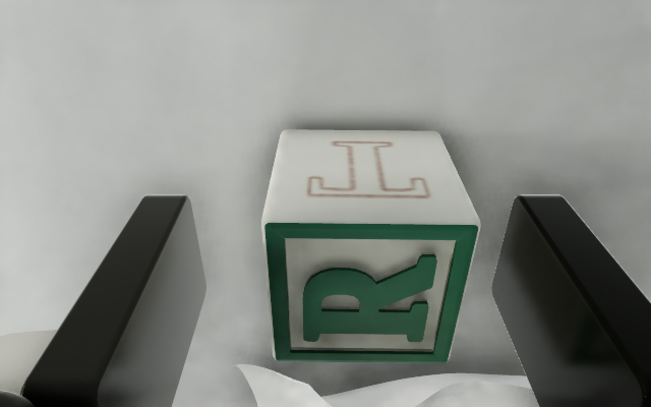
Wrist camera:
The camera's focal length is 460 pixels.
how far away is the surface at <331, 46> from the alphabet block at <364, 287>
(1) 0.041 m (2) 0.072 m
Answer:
1
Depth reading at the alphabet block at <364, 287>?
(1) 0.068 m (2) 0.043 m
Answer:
1
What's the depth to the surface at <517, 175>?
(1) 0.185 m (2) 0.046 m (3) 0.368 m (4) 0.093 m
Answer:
4
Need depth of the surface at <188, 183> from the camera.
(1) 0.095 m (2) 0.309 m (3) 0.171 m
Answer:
1
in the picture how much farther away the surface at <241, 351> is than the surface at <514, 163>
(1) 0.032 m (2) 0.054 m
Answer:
1
